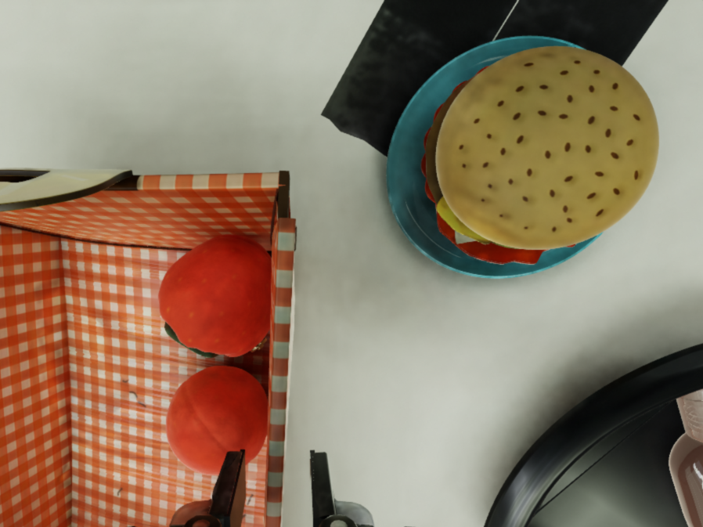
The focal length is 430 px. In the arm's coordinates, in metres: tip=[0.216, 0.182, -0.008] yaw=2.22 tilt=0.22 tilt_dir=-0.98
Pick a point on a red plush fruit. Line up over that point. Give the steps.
Red plush fruit: at (232, 314)
Going straight down, the gripper lands at: (284, 455)
Gap right in the image ≈ -0.019 m
Gap up in the image ≈ 0.063 m
Image right, in the arm's axes = (cos(yaw), sin(yaw)) = (cos(2.22), sin(2.22)) = (-0.605, 0.797)
Image up, in the arm's axes = (-sin(yaw), cos(yaw)) = (-0.797, -0.605)
Move = gap right * image right + gap up * image up = -0.019 * (-0.605, 0.797) + 0.063 * (-0.797, -0.605) = (-0.039, -0.053) m
Target = tip + move = (0.216, 0.182) + (-0.039, -0.053) = (0.177, 0.129) m
Distance to move = sqrt((-0.039)^2 + (-0.053)^2) = 0.066 m
Lined up already (within 0.02 m)? 0.066 >= 0.02, so no
